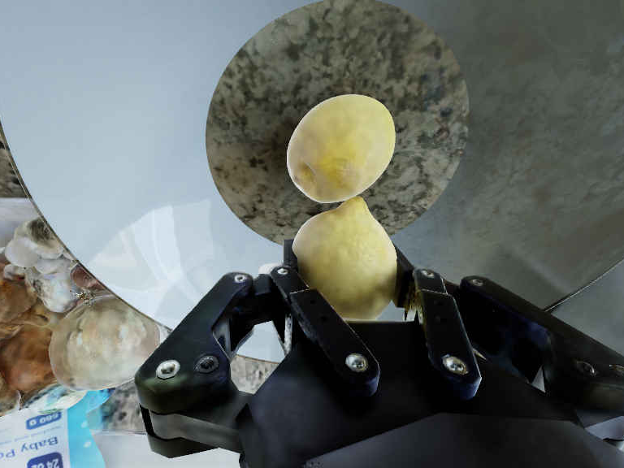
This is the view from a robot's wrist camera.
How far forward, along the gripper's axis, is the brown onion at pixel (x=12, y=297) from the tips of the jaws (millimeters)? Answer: Approximately 59 millimeters
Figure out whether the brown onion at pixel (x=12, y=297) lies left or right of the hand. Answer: Left
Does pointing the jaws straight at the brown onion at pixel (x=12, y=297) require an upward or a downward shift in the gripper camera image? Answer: Down
